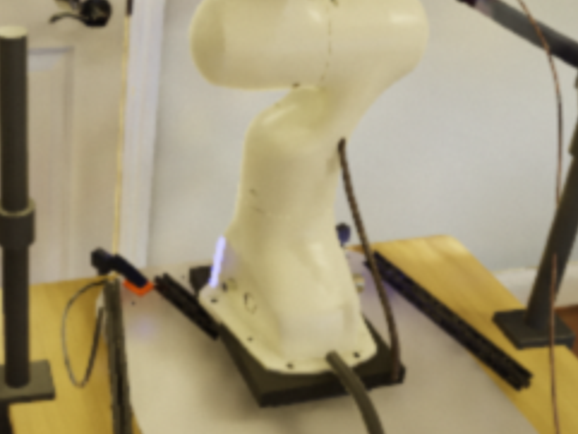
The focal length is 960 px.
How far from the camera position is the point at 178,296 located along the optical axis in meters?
1.196

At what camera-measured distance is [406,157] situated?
232.3 centimetres

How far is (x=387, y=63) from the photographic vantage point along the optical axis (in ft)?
3.320

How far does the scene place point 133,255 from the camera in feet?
7.058

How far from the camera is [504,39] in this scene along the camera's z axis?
224.9 centimetres

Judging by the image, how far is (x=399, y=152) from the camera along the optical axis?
7.566ft

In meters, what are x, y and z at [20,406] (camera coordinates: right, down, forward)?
(-0.294, 0.207, 1.030)

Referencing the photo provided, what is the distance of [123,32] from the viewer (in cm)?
185.8

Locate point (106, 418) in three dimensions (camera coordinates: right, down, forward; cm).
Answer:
(-19.9, 21.8, 103.8)

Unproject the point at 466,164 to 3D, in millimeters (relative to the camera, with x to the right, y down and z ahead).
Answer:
(409, -132, 2409)

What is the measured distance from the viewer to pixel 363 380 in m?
1.085

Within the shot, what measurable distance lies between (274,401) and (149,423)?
0.134m

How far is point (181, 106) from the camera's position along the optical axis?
2.003 m
